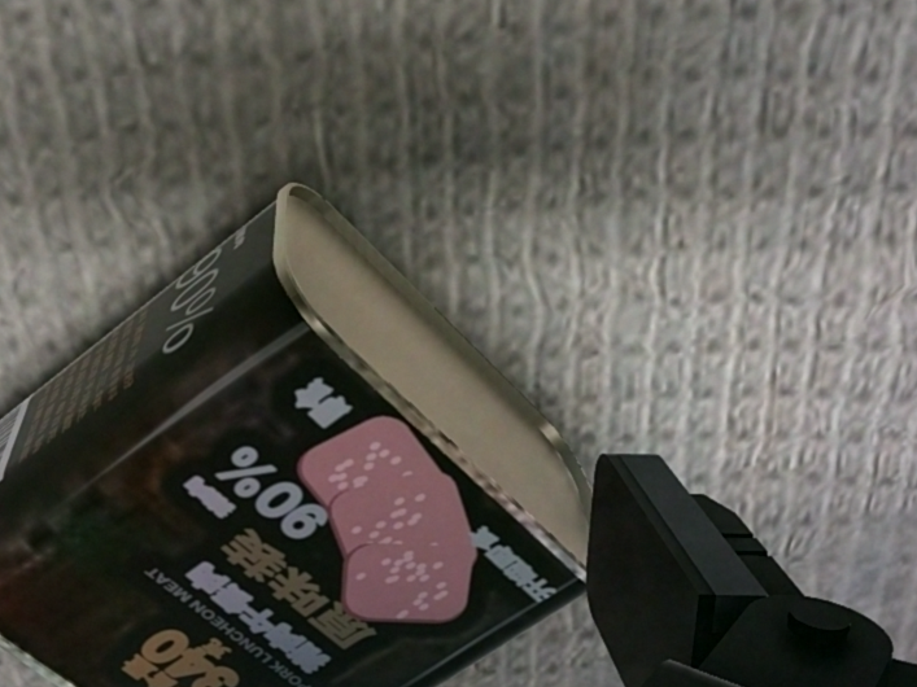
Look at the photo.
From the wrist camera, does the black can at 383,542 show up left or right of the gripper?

Right, I think.

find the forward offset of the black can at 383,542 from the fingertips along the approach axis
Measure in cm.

Around 4.5 cm forward.

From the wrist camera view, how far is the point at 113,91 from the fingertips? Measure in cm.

That's about 9.0 cm.

